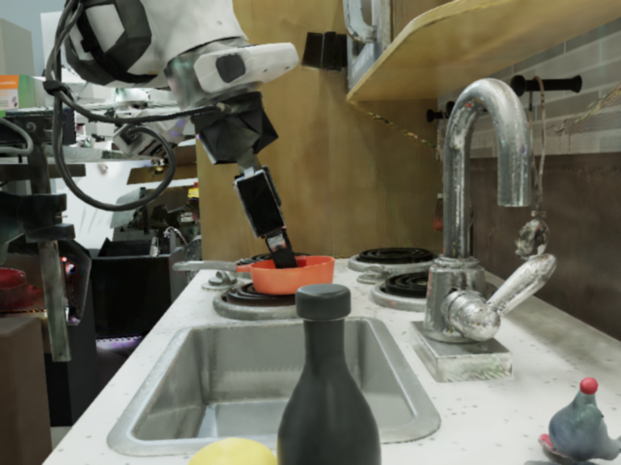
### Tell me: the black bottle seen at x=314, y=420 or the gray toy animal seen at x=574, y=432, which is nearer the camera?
The black bottle is closest.

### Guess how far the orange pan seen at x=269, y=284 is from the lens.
577mm from the camera.

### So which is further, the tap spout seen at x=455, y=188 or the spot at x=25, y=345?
The spot at x=25, y=345, I'd say.

